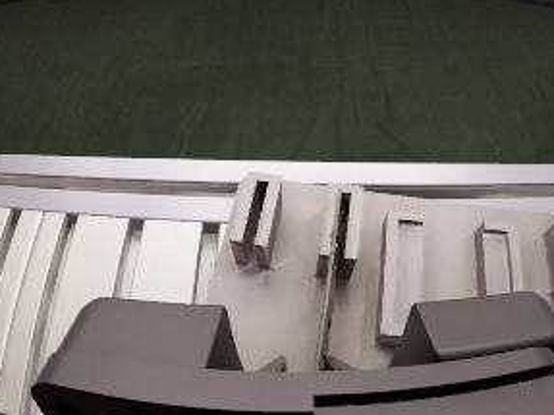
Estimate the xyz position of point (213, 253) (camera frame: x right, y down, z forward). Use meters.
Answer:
(-0.033, 0.024, 0.211)

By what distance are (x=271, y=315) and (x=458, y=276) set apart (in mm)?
87

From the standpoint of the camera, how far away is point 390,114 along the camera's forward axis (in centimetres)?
134.7

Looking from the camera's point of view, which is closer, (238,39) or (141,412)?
(141,412)

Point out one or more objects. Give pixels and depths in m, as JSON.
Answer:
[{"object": "long thin computer component", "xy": [321, 334], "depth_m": 0.139}]

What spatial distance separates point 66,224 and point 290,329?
140mm

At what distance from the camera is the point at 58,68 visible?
1532mm

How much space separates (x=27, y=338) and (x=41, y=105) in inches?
61.27

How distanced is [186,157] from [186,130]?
0.374 feet

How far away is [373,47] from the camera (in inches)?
60.62

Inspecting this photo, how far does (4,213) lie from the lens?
20.9 cm

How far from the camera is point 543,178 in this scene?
8.37 inches

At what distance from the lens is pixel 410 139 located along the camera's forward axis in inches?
50.74

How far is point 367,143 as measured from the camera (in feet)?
4.214

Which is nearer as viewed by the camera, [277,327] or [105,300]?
[105,300]

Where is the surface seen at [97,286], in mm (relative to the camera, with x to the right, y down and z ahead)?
(-88, 41, 188)

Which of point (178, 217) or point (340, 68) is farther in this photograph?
point (340, 68)

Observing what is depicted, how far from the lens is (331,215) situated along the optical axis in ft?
0.557
